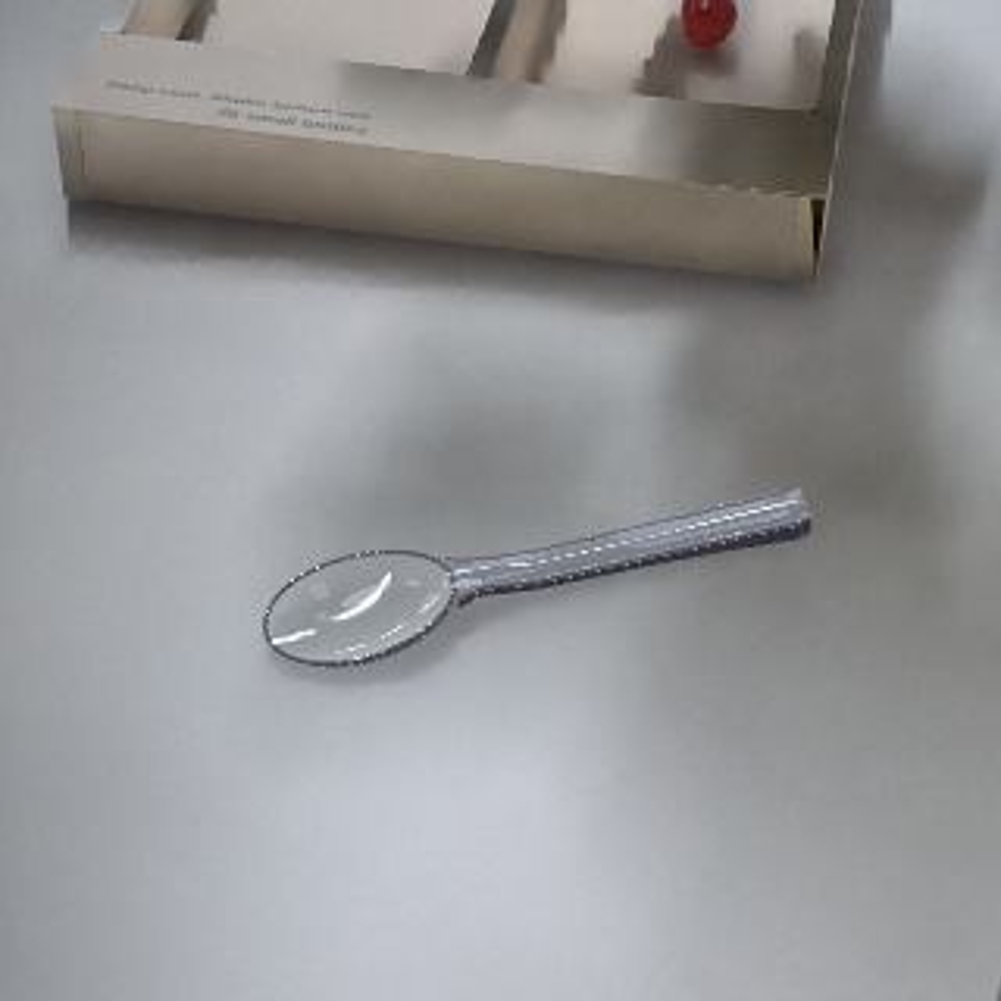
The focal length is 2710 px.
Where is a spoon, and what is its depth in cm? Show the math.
Position in the image: (401, 602)
Endpoints: (265, 636), (733, 500)
Apparent size = sqrt((733 - 265)^2 + (636 - 500)^2) = 487 px
Physical size: about 10.3 cm
Depth = focal length * physical size / apparent size = 2710 * 10.3 / 487 = 57.3 cm
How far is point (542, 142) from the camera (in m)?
0.634
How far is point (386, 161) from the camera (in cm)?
63.1
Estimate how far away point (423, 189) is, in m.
0.636
